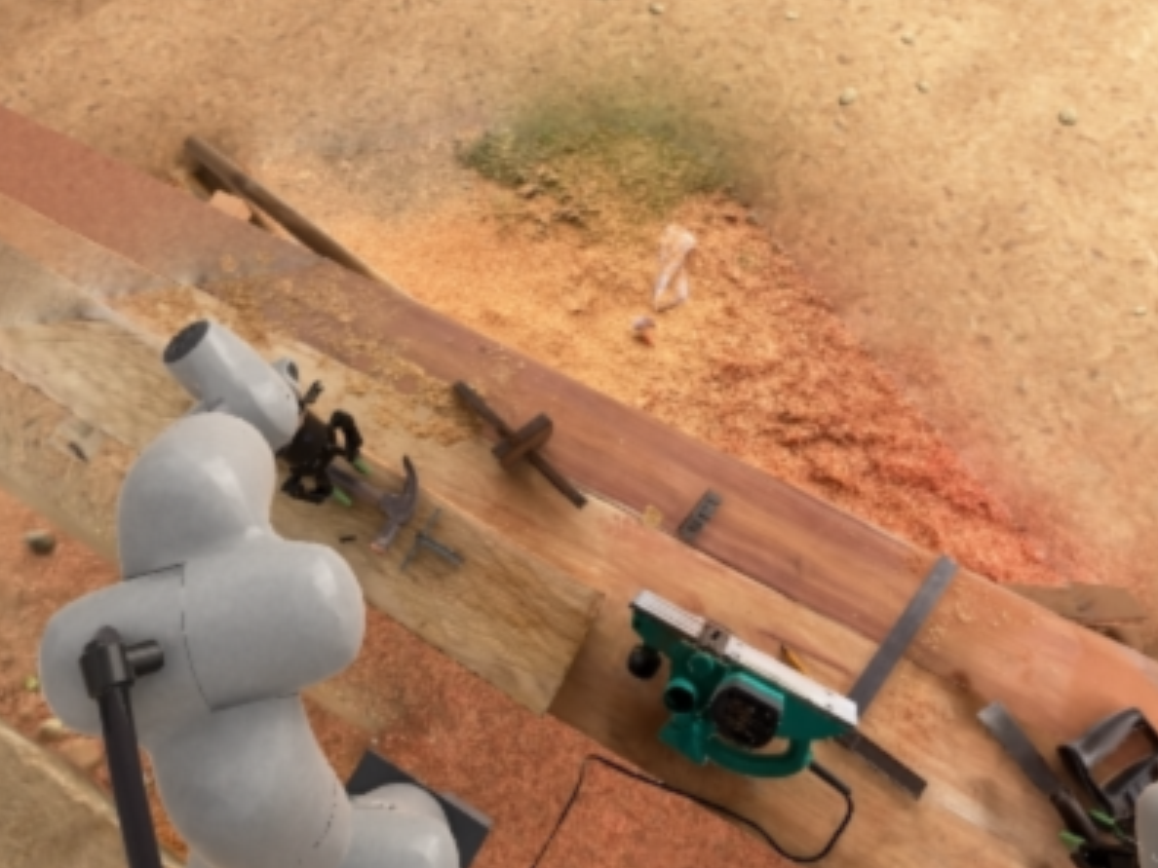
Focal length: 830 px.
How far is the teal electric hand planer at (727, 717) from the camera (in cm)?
108.7
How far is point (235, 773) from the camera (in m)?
0.55
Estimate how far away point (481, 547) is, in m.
1.18
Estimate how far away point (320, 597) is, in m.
0.57
